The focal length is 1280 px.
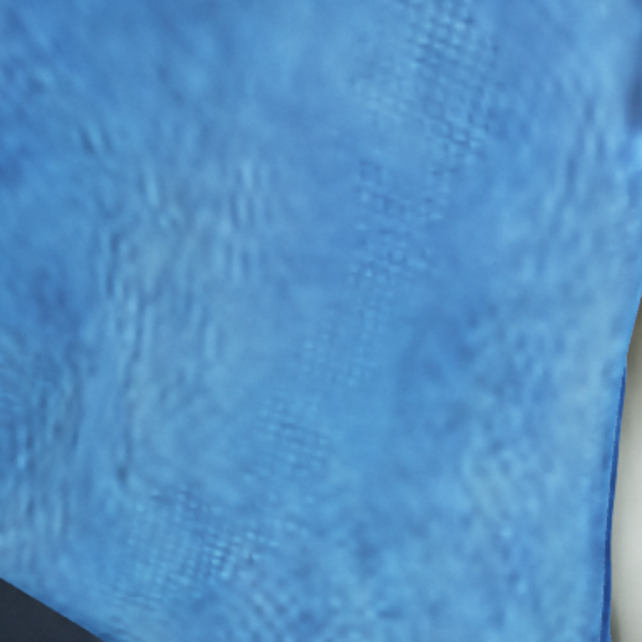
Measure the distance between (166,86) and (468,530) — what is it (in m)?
0.06

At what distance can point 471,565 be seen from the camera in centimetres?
13.9

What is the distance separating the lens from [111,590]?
0.506 feet

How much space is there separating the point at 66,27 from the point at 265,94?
0.02 meters

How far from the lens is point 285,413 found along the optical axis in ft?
0.45

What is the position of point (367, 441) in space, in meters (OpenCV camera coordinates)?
(0.005, 0.013, 0.138)

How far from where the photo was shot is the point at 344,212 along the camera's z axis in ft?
0.42

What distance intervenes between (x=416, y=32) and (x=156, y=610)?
0.07 metres

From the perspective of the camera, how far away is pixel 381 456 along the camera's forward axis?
13.9 centimetres

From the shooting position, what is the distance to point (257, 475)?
5.58 inches

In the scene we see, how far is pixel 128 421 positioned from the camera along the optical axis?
14.4 cm

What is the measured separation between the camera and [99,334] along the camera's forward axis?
0.15 m

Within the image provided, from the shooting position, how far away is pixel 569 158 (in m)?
0.12

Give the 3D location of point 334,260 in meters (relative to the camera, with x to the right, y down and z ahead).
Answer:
(0.001, -0.006, 0.131)

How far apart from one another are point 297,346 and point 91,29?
3.8 centimetres

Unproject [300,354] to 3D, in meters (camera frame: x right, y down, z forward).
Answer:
(-0.002, 0.004, 0.135)

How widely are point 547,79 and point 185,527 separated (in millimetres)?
65

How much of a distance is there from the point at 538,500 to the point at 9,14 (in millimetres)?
75
